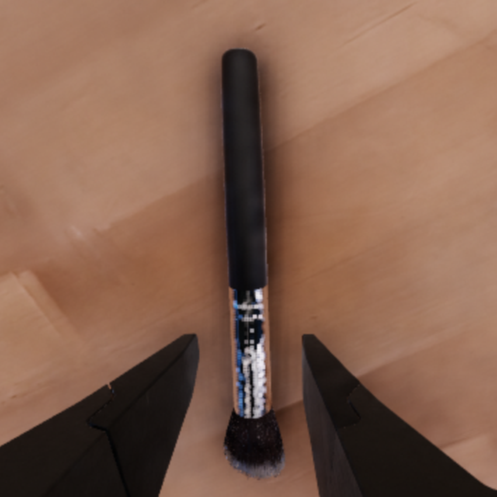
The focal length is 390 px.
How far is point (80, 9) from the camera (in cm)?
11.4
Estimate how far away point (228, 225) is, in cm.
12.1
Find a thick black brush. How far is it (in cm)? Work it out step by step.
Position in the image: (246, 451)
Endpoints: (251, 50), (254, 478)
Span in pixels = √((254 - 251)² + (478 - 50)²) = 428 px
Real span ≈ 13.9 cm
Depth = focal length · real span / span in pixels = 390 · 13.9 / 428 = 12.7 cm
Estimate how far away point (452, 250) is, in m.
0.135
